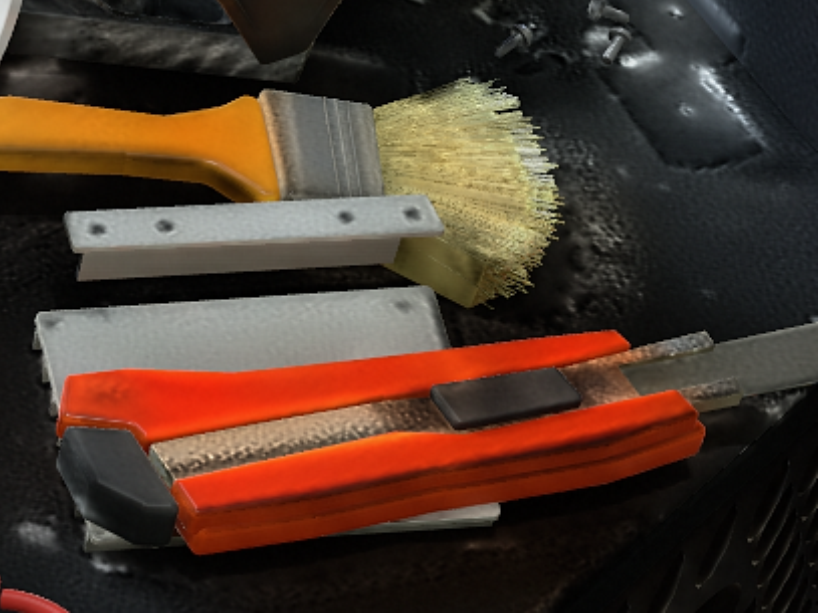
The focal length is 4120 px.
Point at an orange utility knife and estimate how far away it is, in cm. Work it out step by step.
Pixel: (310, 459)
Opposite edges: (58, 469), (697, 419)
Size in the image = √((697 − 58)² + (469 − 419)²) = 641 px
Real size ≈ 14.7 cm
Distance = focal length × real size ÷ size in the image = 4120 × 14.7 ÷ 641 = 94.5 cm
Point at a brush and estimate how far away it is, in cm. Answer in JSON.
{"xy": [415, 147], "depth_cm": 96.9}
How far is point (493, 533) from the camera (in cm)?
92.1
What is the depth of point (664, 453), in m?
0.925
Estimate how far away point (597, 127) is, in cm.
101.4
